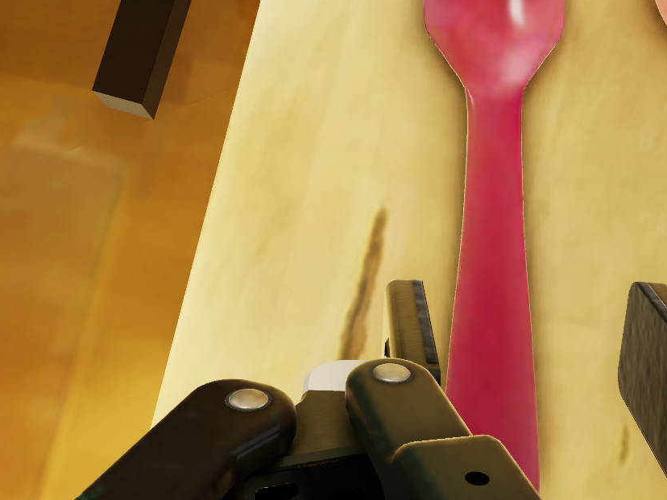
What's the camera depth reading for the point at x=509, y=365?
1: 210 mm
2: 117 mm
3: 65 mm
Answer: 1
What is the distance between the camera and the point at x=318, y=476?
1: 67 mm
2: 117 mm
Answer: 2
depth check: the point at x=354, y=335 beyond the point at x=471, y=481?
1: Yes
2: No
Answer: 1
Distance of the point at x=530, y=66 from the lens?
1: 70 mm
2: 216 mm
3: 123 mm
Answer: 2
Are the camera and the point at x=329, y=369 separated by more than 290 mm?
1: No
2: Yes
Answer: 1
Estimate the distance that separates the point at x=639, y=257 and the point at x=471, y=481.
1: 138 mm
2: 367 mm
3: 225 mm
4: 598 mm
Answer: 1
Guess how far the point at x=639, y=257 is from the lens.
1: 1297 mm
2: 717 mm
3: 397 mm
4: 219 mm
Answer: 4
